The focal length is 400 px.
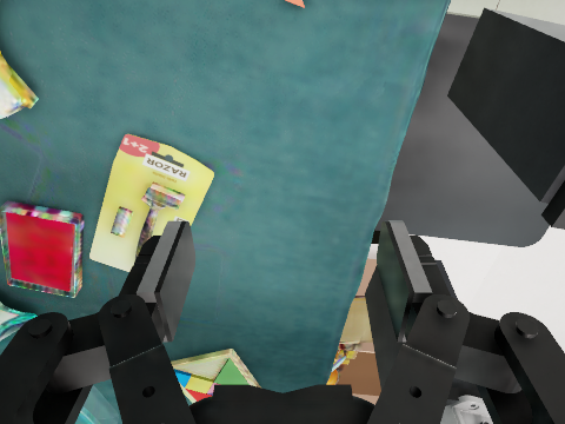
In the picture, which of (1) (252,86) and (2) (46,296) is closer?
(1) (252,86)

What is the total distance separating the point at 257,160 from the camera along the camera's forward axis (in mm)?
398

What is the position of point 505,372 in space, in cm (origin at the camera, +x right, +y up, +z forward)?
(5.7, -4.1, 10.1)

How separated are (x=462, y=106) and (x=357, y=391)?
1209 millimetres

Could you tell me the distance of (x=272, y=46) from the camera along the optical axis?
1.100 feet

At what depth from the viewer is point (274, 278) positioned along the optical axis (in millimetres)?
492

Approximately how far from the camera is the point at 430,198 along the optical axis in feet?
3.469

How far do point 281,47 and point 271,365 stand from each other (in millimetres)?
454

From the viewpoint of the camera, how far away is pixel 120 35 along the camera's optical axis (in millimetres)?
336

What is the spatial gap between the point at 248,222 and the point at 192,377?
0.308 m

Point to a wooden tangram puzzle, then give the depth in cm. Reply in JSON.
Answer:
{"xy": [208, 370], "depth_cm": 60.5}

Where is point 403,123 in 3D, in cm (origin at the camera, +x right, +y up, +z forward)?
(11.3, 8.3, 36.9)

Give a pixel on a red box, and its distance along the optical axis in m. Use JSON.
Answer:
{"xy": [51, 238], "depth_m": 0.445}

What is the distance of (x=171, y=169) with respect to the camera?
1.325 ft

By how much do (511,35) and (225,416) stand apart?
0.603 m

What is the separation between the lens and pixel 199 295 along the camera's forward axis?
1.689 feet

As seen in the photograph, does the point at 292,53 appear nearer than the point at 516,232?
Yes

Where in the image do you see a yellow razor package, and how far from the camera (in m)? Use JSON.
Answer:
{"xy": [173, 185], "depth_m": 0.415}

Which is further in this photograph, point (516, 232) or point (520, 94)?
point (516, 232)

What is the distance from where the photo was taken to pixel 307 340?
1.841ft
